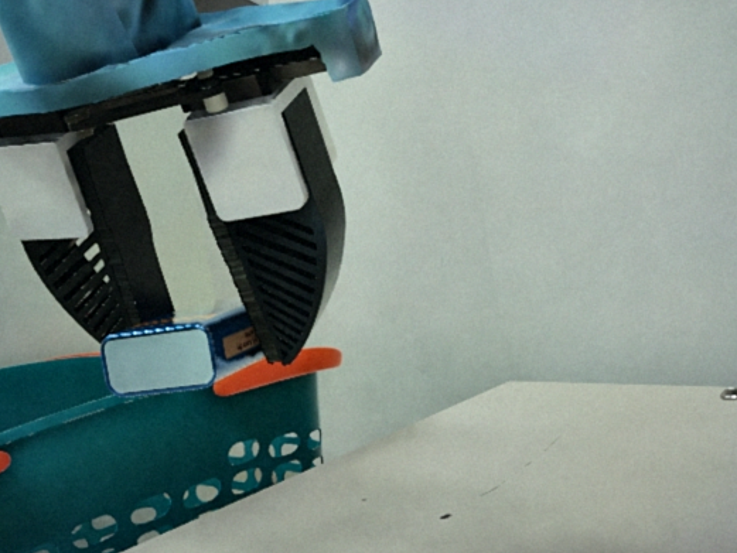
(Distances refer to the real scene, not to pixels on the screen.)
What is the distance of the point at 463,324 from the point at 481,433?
15.1 cm

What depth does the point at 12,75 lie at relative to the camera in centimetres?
34.0

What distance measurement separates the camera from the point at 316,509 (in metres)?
0.511

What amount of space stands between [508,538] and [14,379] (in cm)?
45.1

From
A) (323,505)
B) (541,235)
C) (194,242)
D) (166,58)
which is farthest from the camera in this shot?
(194,242)

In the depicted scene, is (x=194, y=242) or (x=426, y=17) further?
(x=194, y=242)

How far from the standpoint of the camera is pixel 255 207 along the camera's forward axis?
0.325m

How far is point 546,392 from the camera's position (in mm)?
668

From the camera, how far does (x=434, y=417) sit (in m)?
0.651

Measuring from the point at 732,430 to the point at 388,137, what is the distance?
0.333 metres

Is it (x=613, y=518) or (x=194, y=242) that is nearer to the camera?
(x=613, y=518)

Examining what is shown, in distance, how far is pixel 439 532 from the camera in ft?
1.483

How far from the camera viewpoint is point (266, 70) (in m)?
0.311

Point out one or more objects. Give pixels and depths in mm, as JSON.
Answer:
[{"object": "blue box", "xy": [211, 331], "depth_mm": 326}]

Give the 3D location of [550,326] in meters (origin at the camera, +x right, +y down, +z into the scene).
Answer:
(0.119, 0.032, 0.685)

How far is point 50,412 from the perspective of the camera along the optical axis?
771mm

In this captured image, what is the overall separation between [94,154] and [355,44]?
0.331 ft

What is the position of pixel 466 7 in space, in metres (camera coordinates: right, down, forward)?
(0.064, -0.175, 0.683)
